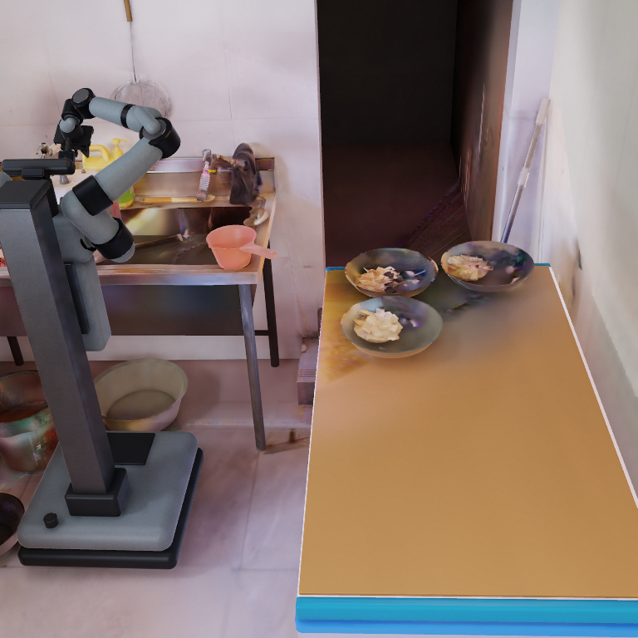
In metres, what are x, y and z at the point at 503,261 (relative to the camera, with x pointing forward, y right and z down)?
(2.248, 0.520, -0.163)

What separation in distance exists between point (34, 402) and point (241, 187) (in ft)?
3.632

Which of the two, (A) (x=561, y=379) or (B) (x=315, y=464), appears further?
(A) (x=561, y=379)

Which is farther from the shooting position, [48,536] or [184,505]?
[184,505]

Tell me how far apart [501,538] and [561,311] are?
789 mm

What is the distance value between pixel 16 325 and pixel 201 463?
772 mm

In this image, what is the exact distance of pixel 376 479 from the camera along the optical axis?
1.589 m

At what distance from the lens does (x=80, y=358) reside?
213.8cm

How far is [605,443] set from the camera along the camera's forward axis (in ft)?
5.392

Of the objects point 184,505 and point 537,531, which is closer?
point 537,531

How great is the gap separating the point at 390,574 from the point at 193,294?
135.4 centimetres

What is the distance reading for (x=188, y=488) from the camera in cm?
258.8

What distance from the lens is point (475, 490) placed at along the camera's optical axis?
1.552 m

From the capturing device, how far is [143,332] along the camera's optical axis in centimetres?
262.9

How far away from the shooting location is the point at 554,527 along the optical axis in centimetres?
146.7

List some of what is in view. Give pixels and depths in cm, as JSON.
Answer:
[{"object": "pink plastic water ladle", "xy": [234, 246], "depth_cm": 249.9}, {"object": "tap", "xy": [200, 193], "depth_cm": 265.0}, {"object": "tan food", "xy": [463, 269], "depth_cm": 217.7}, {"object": "shallow grey container", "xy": [424, 323], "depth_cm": 200.4}, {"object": "dark cloth", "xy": [244, 175], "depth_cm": 278.1}]

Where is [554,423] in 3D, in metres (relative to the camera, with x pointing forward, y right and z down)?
(1.701, 0.504, 0.223)

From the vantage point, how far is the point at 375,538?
1466mm
